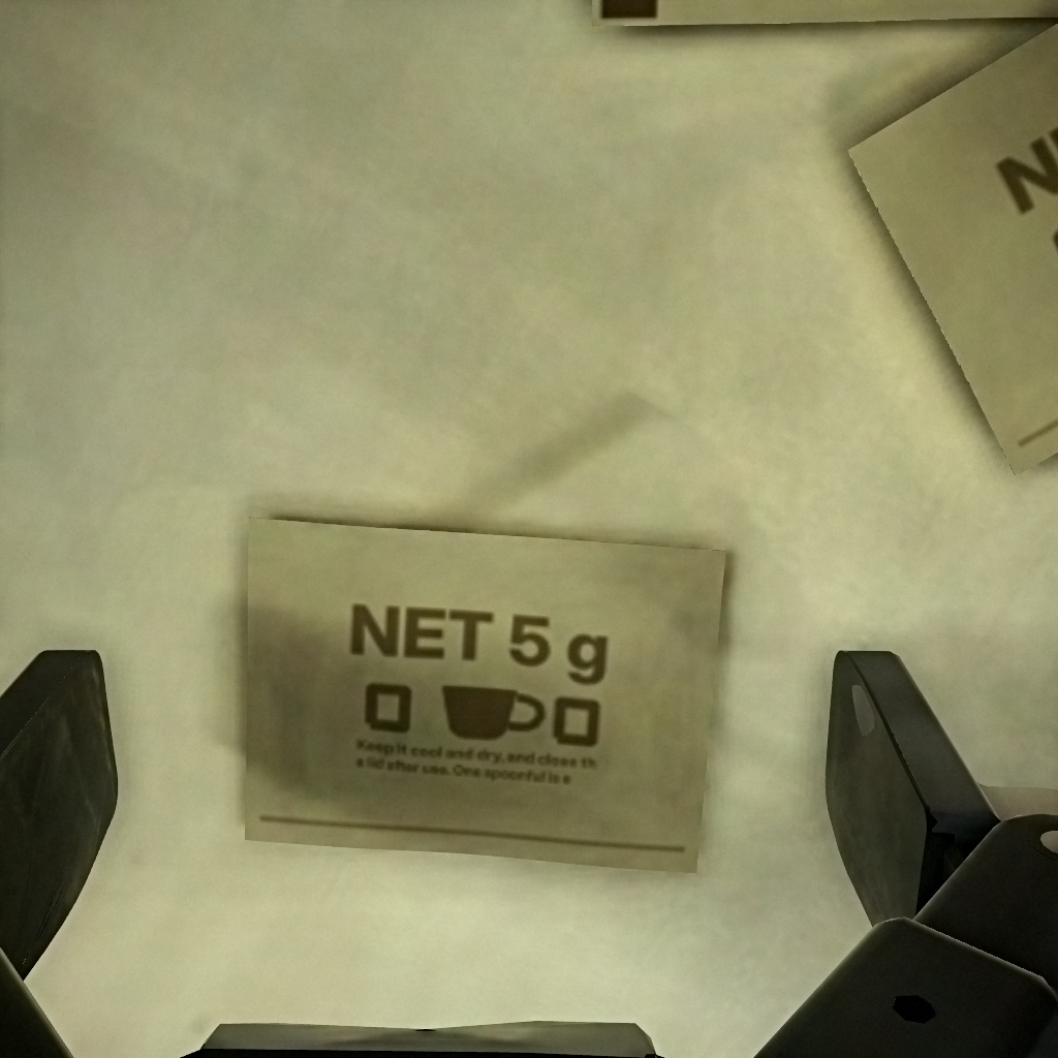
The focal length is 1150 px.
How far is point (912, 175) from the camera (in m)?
0.138
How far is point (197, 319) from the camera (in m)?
0.148
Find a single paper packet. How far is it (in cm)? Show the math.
Position in the image: (399, 680)
Edge pixels: (247, 678), (711, 712)
Apparent span = sqrt((711 - 247)^2 + (712 - 678)^2) = 465 px
True span: about 6.3 cm
Distance = focal length * true span / apparent span = 1150 * 6.3 / 465 = 15.6 cm
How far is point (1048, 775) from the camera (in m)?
0.160
